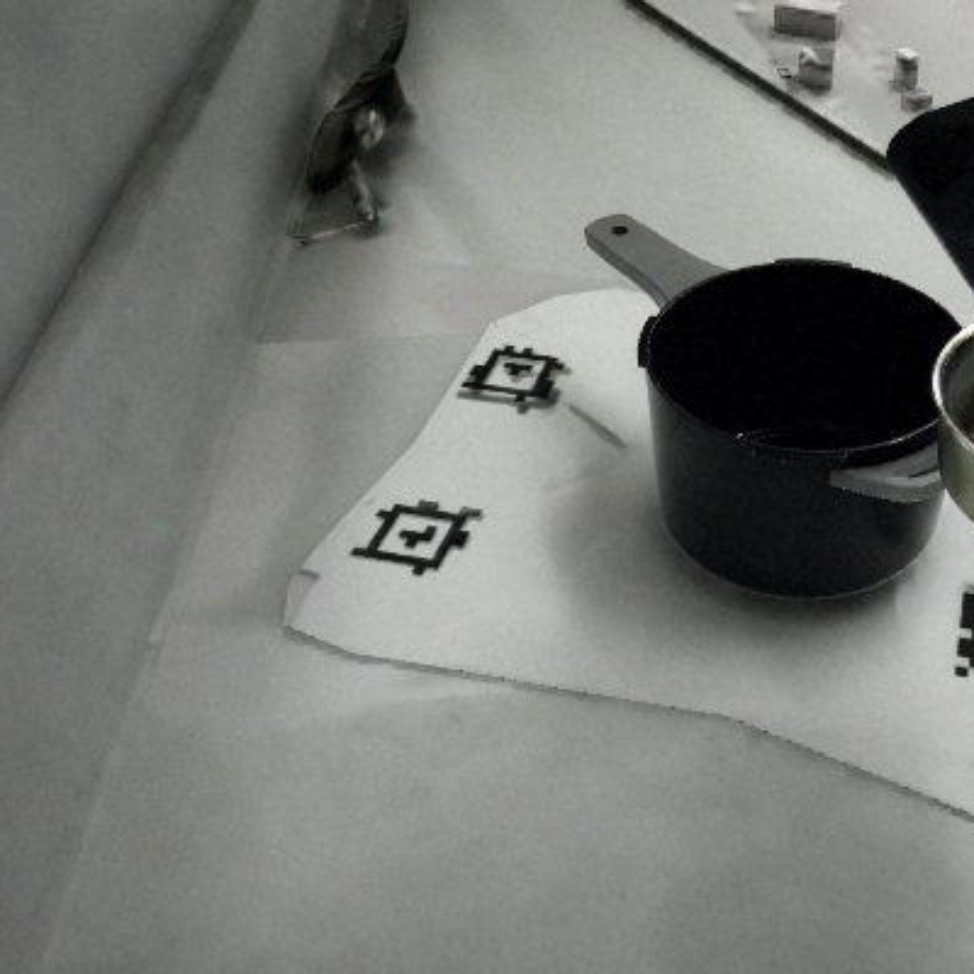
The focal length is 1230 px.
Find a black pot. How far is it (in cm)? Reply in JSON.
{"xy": [821, 458], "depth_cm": 38.2}
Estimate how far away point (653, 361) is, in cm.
44.1
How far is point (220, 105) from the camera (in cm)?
56.0
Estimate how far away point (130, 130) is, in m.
0.489
